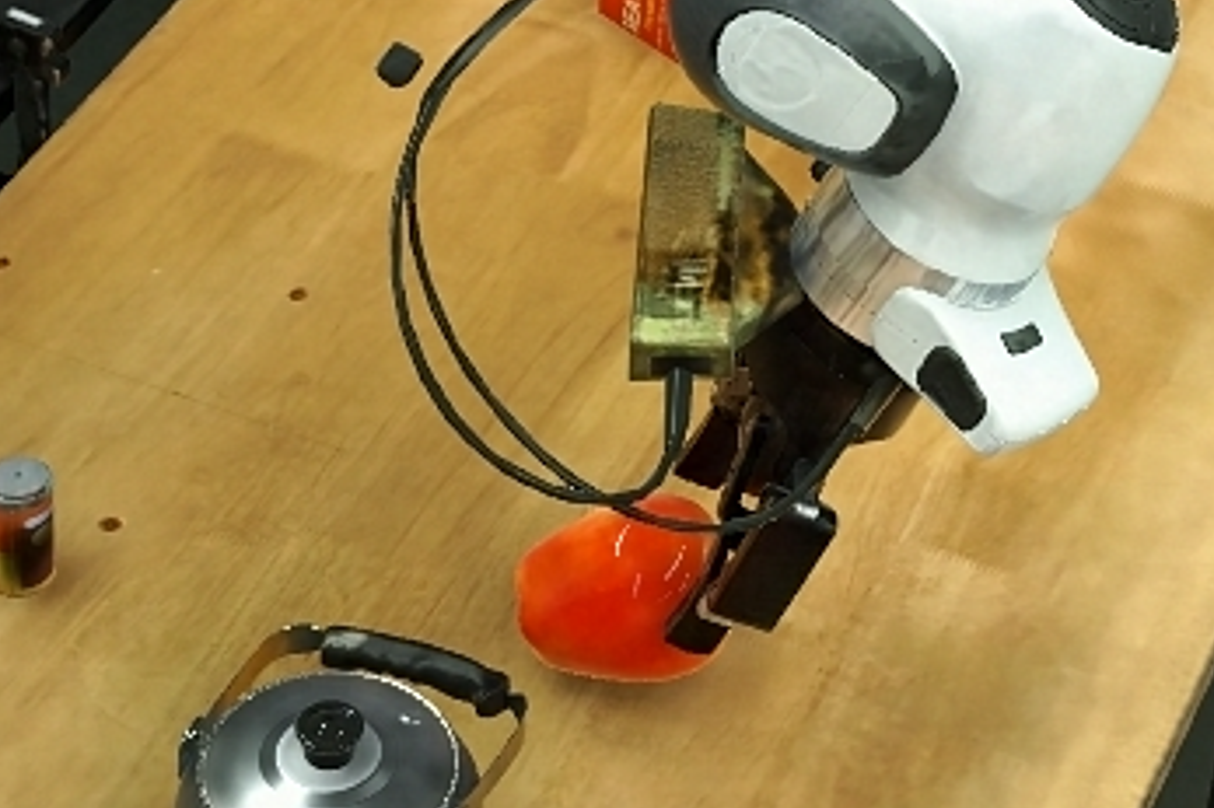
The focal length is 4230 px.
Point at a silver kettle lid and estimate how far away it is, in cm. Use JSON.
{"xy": [306, 736], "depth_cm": 155.0}
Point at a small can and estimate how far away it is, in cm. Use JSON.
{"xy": [29, 529], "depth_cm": 169.6}
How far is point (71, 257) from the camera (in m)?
1.886
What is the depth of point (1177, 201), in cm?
201.4
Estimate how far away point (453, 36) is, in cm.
204.7
